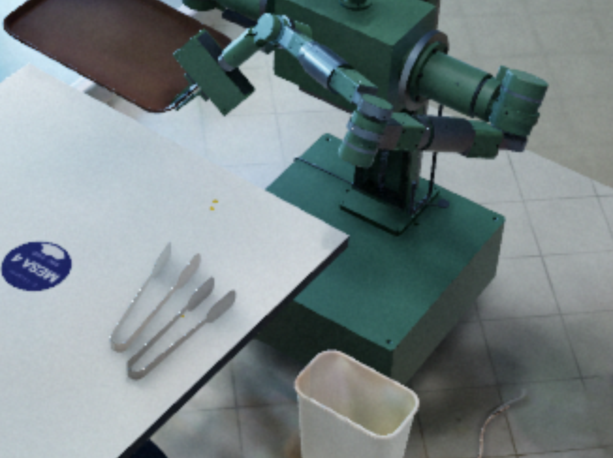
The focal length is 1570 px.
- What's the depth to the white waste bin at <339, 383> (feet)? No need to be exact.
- roughly 11 feet
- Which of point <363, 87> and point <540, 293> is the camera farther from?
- point <540, 293>
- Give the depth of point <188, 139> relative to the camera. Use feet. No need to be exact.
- roughly 14 feet
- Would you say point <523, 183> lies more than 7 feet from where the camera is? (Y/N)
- Y
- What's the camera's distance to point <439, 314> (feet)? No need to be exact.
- roughly 12 feet
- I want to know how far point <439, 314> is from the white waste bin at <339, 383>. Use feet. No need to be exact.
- roughly 1 foot
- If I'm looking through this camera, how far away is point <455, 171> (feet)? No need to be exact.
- roughly 13 feet
